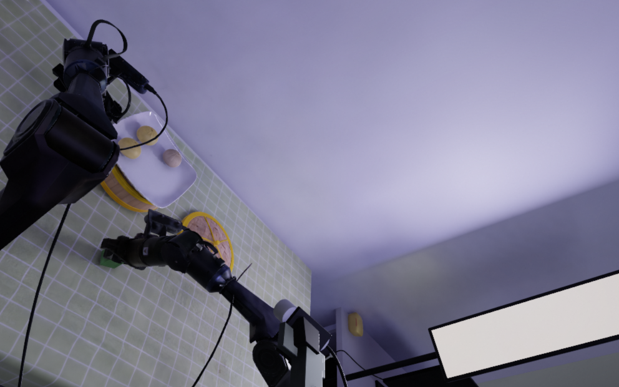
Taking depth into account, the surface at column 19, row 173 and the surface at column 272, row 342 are 44.6 centimeters apart.
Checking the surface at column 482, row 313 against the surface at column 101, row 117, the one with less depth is the surface at column 101, row 117.
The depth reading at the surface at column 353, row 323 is 188.1 centimeters.
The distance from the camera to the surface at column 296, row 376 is 44.7 centimeters.
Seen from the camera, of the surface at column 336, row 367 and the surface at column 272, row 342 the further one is the surface at column 336, row 367.
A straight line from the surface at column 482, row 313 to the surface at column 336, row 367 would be 92.8 centimeters long.
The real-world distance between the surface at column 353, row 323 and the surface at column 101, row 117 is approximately 159.8 centimeters.
